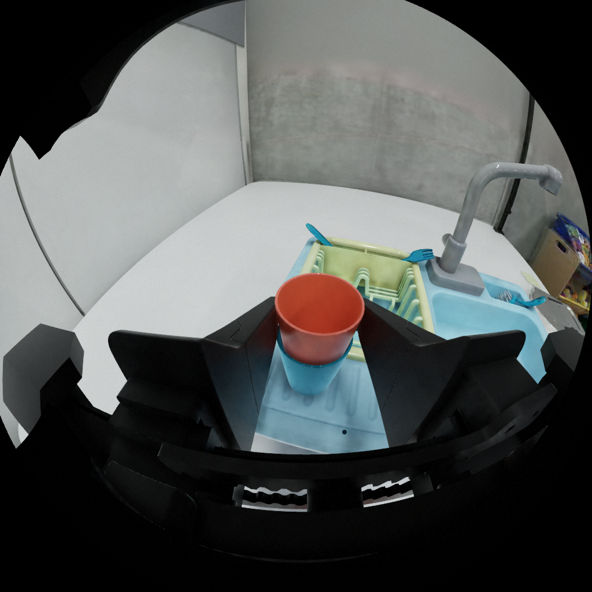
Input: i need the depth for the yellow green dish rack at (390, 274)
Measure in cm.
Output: 27.0 cm.
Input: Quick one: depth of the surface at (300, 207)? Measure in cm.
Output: 65.8 cm.
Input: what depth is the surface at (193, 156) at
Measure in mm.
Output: 537 mm.
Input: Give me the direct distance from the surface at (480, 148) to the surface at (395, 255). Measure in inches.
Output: 34.2 in.
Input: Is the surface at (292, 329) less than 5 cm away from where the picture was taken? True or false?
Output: False.
